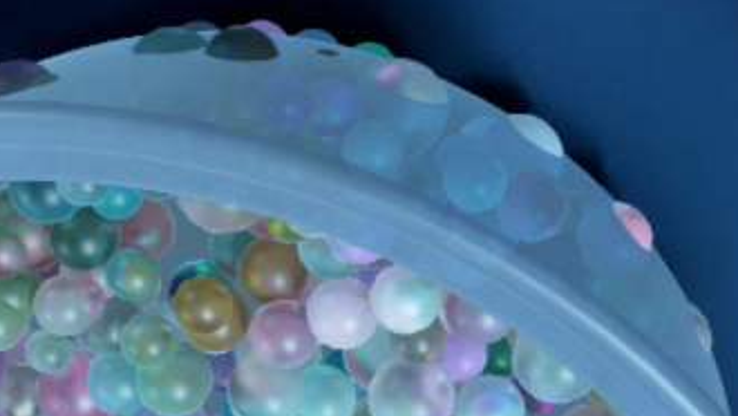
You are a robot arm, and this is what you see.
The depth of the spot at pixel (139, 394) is 0.200 metres.
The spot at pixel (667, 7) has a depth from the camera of 0.188 metres.
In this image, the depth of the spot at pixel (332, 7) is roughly 0.195 metres.
